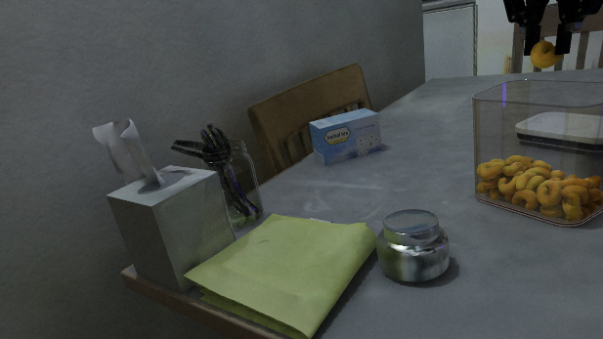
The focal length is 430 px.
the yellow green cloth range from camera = 0.477 m.
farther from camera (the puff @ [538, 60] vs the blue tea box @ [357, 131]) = The blue tea box.
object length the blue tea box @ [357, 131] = 0.141 m.
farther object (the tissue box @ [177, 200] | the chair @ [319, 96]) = The chair.
